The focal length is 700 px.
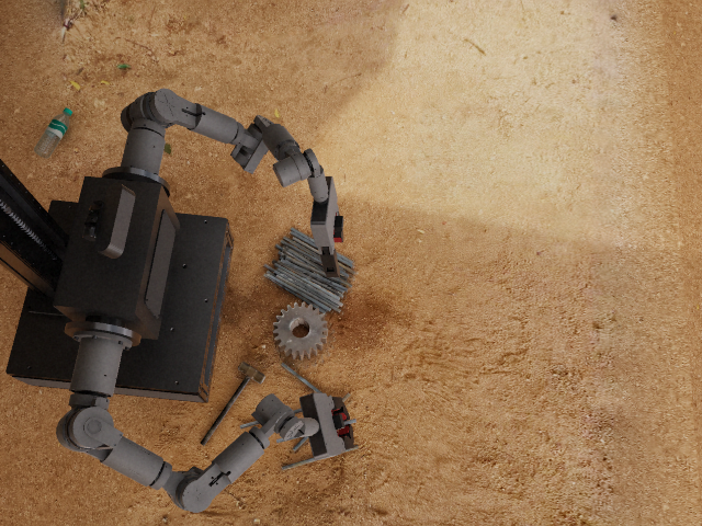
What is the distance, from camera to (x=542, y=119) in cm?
265.6

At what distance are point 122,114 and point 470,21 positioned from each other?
157.3 cm

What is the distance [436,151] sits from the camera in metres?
2.596

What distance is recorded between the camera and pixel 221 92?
265.6 centimetres

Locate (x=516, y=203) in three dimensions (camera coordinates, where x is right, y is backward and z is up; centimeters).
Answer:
(60.0, -254.0, 21.7)

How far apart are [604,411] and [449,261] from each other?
0.714 m

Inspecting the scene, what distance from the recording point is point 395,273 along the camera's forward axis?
7.977 feet

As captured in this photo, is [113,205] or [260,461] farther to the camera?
[260,461]

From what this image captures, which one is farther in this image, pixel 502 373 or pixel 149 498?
pixel 502 373

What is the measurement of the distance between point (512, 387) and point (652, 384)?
473 mm

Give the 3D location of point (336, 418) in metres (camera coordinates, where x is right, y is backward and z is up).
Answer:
(-0.042, -1.993, -0.443)

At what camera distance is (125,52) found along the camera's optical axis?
2694mm

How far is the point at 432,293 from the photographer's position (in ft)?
7.895

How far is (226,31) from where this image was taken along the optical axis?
2756mm

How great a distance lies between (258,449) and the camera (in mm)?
1688

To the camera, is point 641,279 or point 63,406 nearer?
point 63,406

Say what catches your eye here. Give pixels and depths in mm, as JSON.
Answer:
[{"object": "grey steel gear", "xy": [304, 344], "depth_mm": 2253}, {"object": "hammer", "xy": [253, 375], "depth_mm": 2252}, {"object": "clear water bottle", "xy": [44, 149], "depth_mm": 2458}]

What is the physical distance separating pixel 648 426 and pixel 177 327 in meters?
1.546
